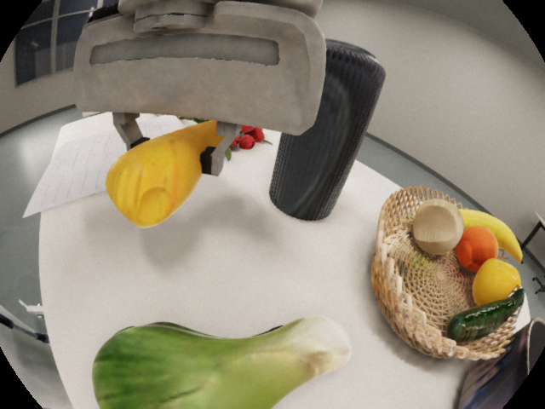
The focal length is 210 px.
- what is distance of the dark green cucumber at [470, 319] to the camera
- About 4.8 inches
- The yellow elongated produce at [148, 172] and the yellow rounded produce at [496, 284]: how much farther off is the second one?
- About 1.4 inches
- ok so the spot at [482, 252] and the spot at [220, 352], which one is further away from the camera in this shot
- The spot at [482, 252]
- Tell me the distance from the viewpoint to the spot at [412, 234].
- About 10.8 inches
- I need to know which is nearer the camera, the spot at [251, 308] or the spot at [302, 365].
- The spot at [302, 365]
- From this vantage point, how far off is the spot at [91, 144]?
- About 12.5 inches
